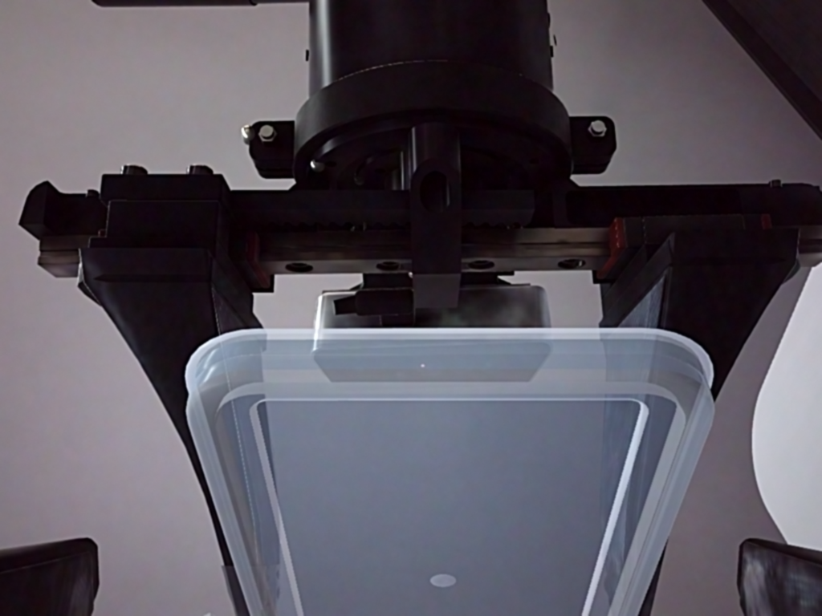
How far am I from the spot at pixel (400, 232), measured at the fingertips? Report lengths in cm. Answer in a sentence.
The distance separating the spot at pixel (400, 232) from the fingertips is 8.2 centimeters.

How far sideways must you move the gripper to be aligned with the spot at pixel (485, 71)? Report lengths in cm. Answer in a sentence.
I need to move sideways to line up with the spot at pixel (485, 71), and the move is 1.4 centimeters to the right.

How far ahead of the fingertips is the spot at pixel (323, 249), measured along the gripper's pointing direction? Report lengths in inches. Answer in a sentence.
Ignoring sideways offset, the spot at pixel (323, 249) is ahead of the fingertips along the tool axis by 2.8 inches.

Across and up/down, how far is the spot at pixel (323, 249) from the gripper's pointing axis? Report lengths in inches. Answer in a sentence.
The sideways and vertical offset from the gripper's axis to the spot at pixel (323, 249) is 0.8 inches to the left and 1.5 inches up.

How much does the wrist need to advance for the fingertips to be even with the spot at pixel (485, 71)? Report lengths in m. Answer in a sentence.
The approach-axis offset between the TCP and the spot at pixel (485, 71) is 0.058 meters.

